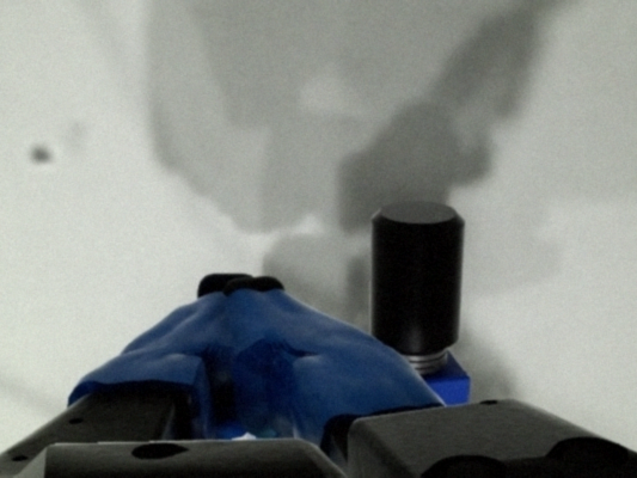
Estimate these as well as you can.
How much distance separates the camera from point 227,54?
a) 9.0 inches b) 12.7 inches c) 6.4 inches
c) 6.4 inches
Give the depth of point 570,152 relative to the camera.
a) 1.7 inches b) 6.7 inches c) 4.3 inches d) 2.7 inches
b) 6.7 inches
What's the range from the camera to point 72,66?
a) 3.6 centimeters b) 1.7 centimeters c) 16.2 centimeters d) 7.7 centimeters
c) 16.2 centimeters
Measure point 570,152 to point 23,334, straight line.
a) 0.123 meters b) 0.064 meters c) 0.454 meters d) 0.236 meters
a) 0.123 meters
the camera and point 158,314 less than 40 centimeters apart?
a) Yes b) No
a) Yes
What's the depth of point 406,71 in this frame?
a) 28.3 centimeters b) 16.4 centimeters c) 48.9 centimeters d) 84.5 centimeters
b) 16.4 centimeters
